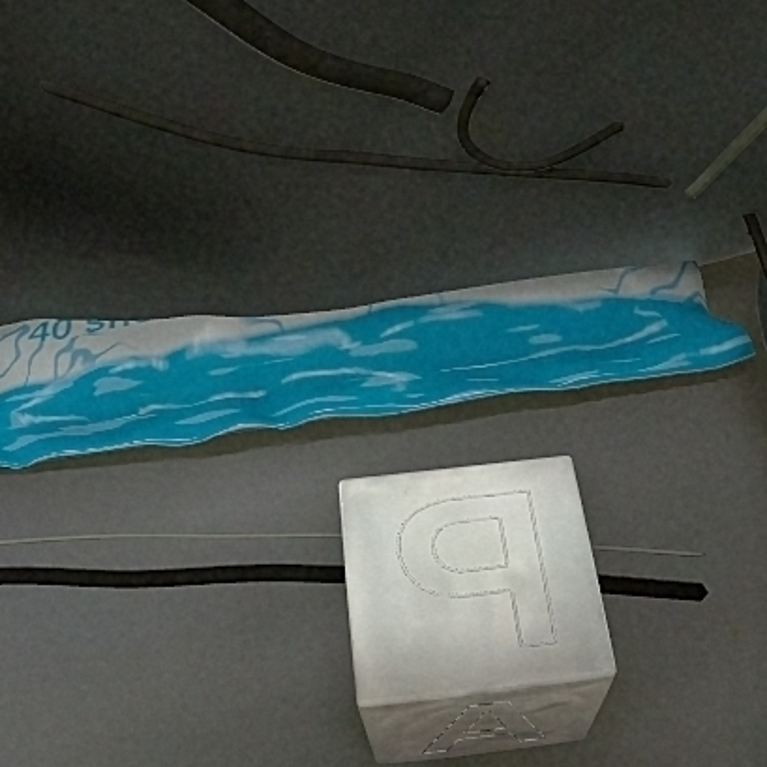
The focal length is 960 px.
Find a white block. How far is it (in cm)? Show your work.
Location: (466, 636)
Edges: (349, 623), (601, 596)
Size in pixels = √((601 - 349)² + (623 - 596)²) = 253 px
Real size ≈ 5.2 cm
Depth = focal length × real size / size in pixels = 960 × 5.2 / 253 = 19.7 cm
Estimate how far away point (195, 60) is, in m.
0.16
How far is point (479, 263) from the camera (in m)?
0.24
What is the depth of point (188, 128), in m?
0.18
